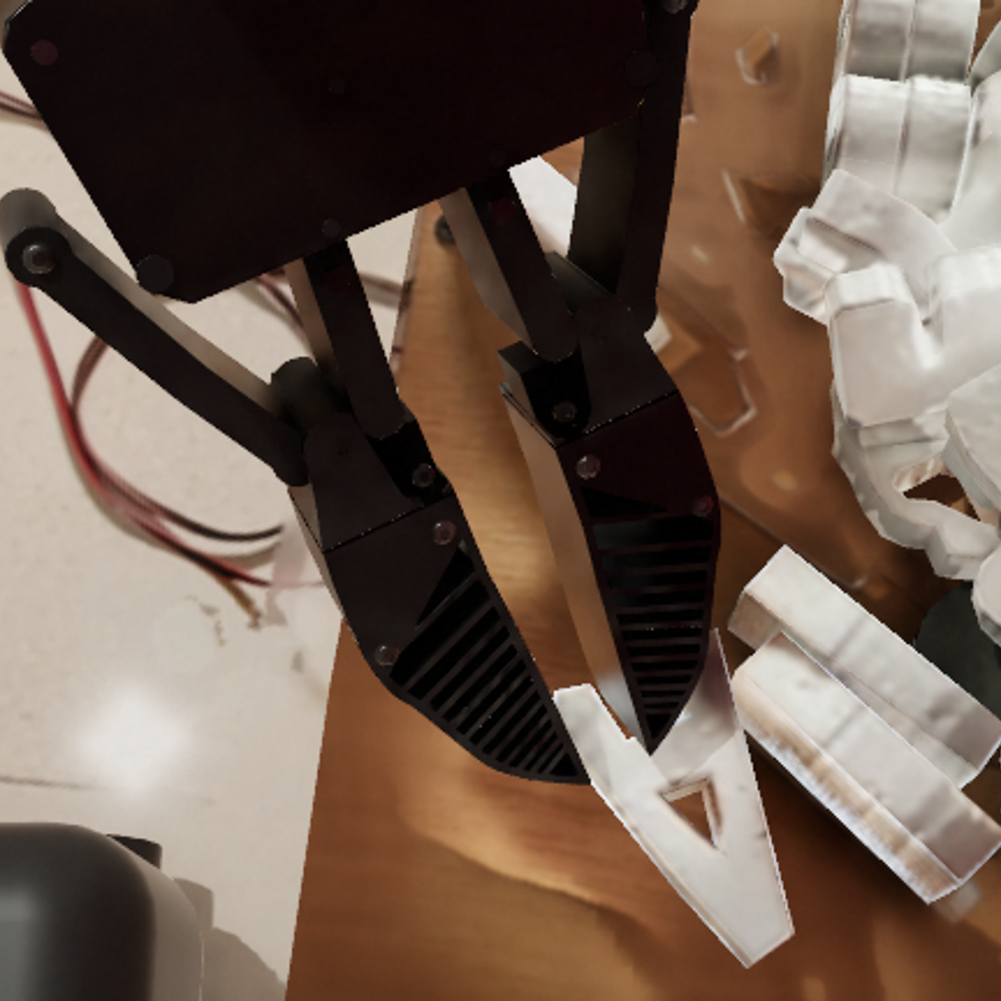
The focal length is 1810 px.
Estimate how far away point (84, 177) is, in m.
0.227
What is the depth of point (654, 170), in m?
0.271
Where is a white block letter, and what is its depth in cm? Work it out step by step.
Location: (839, 772)
Edge pixels: (741, 665), (974, 873)
Size in the image = sqrt((974 - 741)^2 + (873 - 665)^2) = 312 px
Real size: about 6.1 cm
Depth = focal length * real size / size in the image = 1810 * 6.1 / 312 = 35.4 cm
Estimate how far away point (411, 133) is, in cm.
24.0
